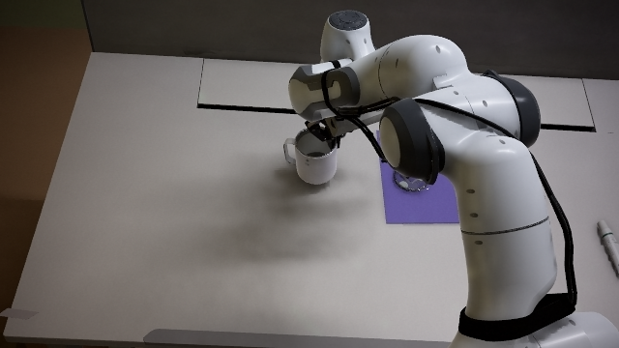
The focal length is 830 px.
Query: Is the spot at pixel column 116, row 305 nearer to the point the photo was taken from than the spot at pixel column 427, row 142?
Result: No
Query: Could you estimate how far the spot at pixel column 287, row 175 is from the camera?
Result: 6 feet
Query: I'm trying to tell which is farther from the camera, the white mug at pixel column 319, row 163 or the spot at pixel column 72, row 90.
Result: The spot at pixel column 72, row 90
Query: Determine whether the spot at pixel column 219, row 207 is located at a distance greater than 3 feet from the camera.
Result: Yes
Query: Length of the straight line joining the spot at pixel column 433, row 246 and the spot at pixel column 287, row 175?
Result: 1 foot
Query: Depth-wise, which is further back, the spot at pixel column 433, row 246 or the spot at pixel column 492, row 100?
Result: The spot at pixel column 433, row 246
